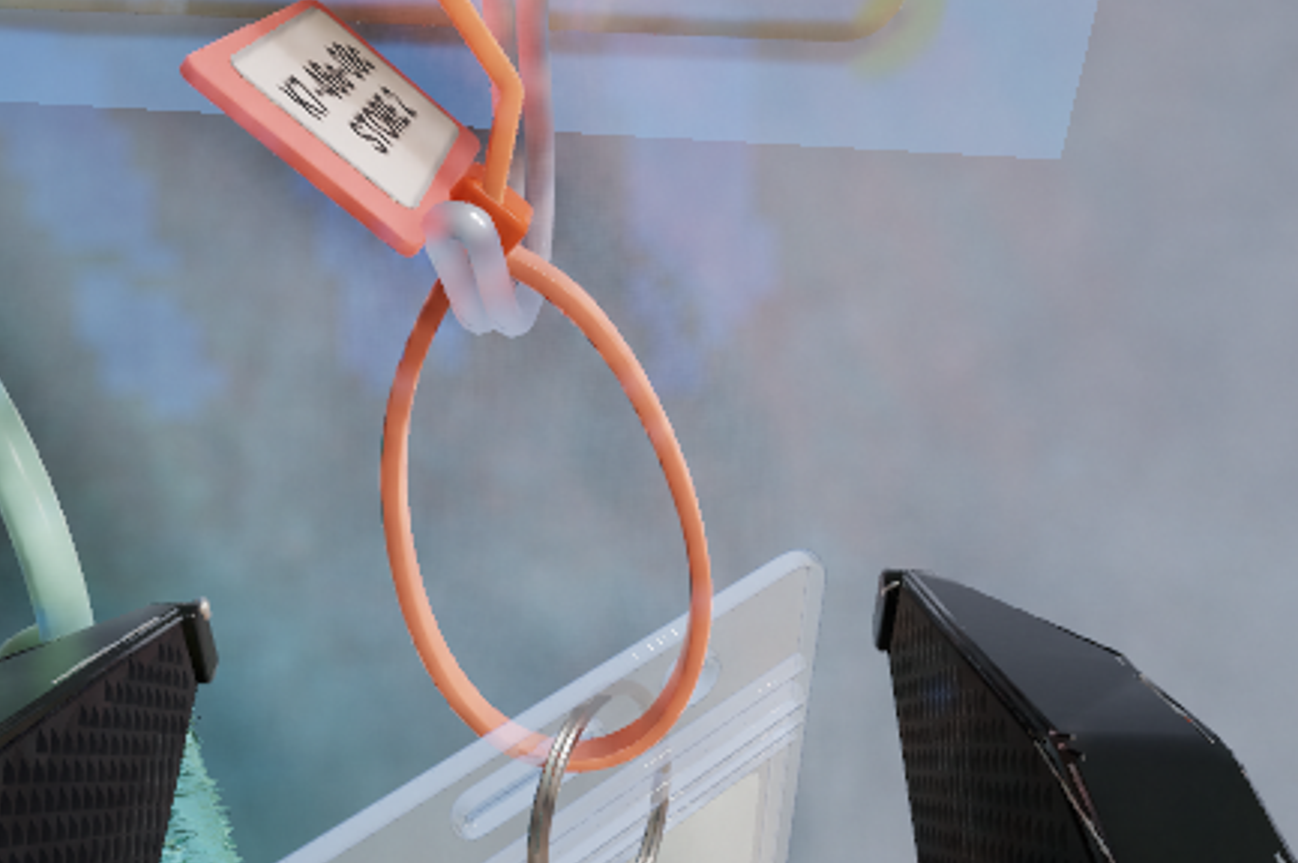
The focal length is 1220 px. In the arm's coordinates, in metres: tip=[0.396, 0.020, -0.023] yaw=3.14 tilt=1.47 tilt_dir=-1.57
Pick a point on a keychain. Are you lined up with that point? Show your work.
Keychain: pixel (622, 768)
Where the gripper would land if it went straight down: (554, 791)
Offset right in the picture ≈ 0.005 m
Offset up in the picture ≈ 0.008 m
Picture right, in the arm's axes = (cos(yaw), sin(yaw)) = (cos(3.14), sin(3.14)) = (-1.000, 0.002)
Picture up, in the arm's axes = (-sin(yaw), cos(yaw)) = (-0.002, -1.000)
Move = offset right × picture right + offset up × picture up = 0.005 × (-1.000, 0.002) + 0.008 × (-0.002, -1.000) = (-0.005, -0.008) m
Goal = tip + move = (0.396, 0.020) + (-0.005, -0.008) = (0.391, 0.012) m
Length of the move = √((-0.005)² + (-0.008)²) = 0.009 m
Lined up (within 0.02 m)? 0.009 < 0.02, so yes
